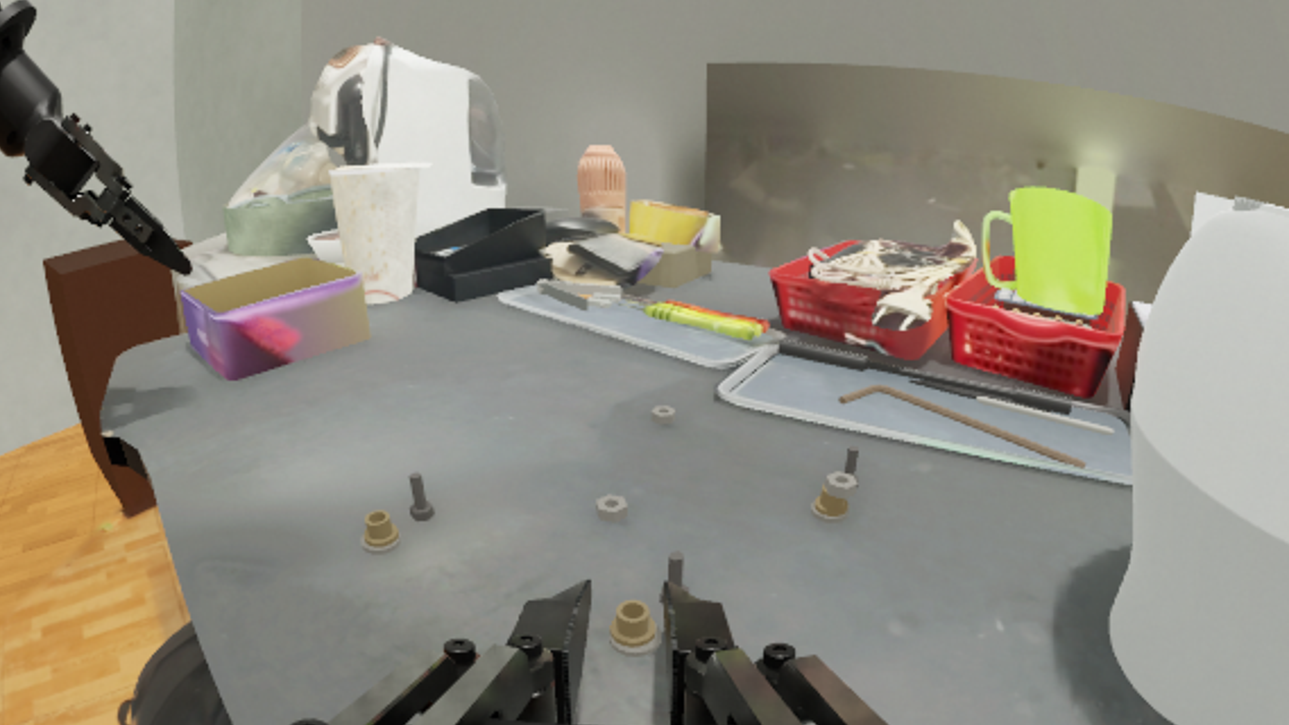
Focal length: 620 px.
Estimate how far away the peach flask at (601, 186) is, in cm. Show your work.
Physical size ~ 8.4 cm
Opposite edges: (601, 145), (601, 217)
Size in pixels = 217 - 145 = 72 px
Distance = focal length * physical size / size in pixels = 620 * 8.4 / 72 = 72.3 cm
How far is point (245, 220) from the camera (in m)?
0.719
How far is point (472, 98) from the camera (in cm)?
70.5
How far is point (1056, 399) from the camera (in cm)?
30.7
